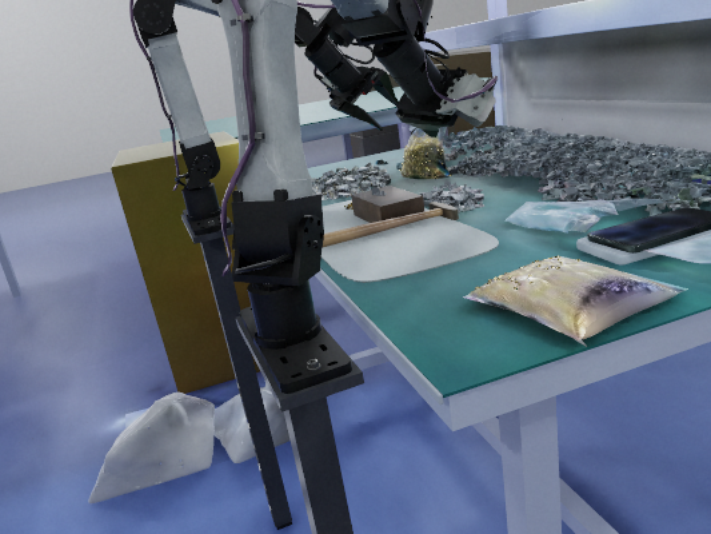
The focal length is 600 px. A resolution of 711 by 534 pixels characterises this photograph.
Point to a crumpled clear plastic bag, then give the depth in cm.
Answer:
[544, 211], 85.0 cm

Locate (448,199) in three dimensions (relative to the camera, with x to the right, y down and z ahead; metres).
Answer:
(0.164, -0.118, 1.044)

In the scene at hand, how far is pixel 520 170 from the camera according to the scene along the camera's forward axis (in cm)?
118.5

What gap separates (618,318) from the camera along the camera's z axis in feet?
1.798

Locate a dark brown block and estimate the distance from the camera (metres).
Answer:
(363, 202), 1.009 metres

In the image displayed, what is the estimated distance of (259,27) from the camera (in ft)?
1.760

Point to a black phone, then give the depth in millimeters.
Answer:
(695, 222), 715 millimeters

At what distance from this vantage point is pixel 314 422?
2.101ft

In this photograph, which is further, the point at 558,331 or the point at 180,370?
the point at 180,370

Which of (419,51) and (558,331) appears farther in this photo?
(419,51)

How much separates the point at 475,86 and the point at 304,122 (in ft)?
6.249

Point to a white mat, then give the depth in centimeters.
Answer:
(407, 254), 82.8 centimeters

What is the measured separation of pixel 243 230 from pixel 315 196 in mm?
79

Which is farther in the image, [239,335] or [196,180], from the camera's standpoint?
[239,335]

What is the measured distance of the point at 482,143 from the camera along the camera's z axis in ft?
5.046

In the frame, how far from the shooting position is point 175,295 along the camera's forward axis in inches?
78.61

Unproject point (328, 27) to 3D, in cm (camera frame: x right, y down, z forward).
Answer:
(-5.1, -45.3, 112.6)

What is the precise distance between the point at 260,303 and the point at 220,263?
2.085 feet

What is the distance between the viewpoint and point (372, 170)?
1.361 m

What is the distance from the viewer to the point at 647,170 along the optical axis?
3.266 ft

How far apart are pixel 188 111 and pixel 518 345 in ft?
2.589
